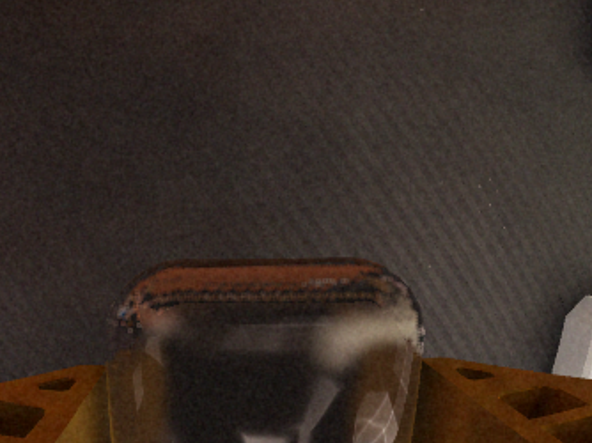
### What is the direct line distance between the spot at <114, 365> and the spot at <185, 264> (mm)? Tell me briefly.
Between the spot at <114, 365> and the spot at <185, 264>, the distance is 20 mm.

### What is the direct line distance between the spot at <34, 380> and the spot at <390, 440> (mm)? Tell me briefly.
Between the spot at <34, 380> and the spot at <390, 440>, the distance is 59 mm.

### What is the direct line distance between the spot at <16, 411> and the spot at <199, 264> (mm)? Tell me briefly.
Between the spot at <16, 411> and the spot at <199, 264>, the distance is 36 mm.

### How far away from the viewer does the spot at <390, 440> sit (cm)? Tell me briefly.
From the viewpoint of this photo, the spot at <390, 440> is 8.0 cm away.

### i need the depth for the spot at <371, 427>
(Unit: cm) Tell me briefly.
Seen from the camera, the spot at <371, 427> lies at a depth of 7.9 cm.

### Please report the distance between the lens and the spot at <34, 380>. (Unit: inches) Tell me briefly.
The camera sees the spot at <34, 380> at a depth of 2.8 in.

